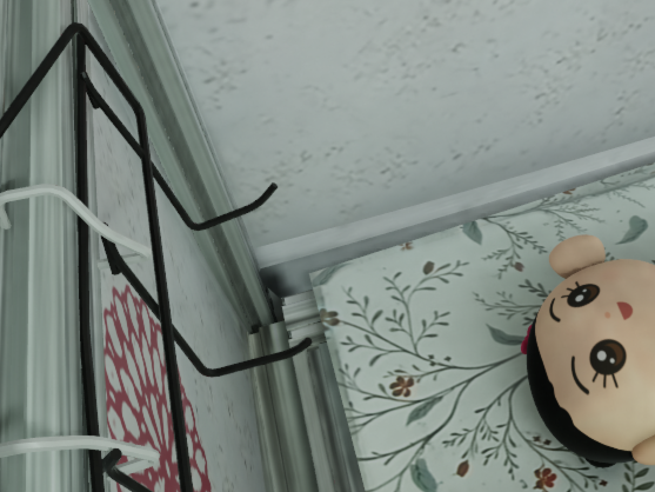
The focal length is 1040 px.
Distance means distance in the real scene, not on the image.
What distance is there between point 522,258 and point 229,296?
0.21 metres

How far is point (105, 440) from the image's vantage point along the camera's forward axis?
0.804 feet

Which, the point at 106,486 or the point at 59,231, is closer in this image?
the point at 106,486

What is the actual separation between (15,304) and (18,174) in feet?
0.16

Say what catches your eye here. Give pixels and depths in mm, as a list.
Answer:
- doll (629, 339): 546 mm

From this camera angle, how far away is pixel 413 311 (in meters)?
0.70

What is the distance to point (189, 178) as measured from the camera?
26.10 inches

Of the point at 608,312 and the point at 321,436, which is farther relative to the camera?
the point at 321,436

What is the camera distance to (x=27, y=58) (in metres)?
0.35

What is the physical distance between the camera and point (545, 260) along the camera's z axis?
702mm

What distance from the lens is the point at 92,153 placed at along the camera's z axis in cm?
33.7

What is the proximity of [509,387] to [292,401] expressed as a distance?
0.521ft

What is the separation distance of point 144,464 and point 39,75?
0.13 meters

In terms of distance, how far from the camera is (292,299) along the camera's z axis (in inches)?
29.70

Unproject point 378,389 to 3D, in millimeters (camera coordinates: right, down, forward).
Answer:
(32, 91, 666)

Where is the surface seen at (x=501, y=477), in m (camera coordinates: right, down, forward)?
(0.102, 0.135, 0.613)

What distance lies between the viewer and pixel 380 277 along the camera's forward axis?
0.72 metres

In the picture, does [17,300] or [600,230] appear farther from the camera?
[600,230]
